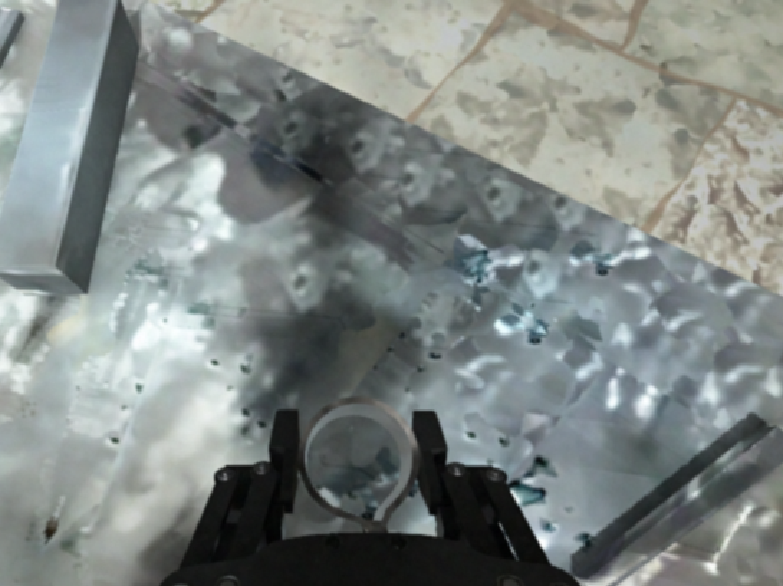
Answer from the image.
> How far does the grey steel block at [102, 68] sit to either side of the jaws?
Left by 13.5 cm.
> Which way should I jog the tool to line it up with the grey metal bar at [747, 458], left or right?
Right.
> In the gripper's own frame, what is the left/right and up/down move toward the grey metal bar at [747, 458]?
Right by 19.7 cm and down by 6.8 cm.
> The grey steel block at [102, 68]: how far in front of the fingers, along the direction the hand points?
Approximately 19.6 cm.
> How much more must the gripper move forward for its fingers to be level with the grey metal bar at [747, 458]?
Approximately 6.8 cm.
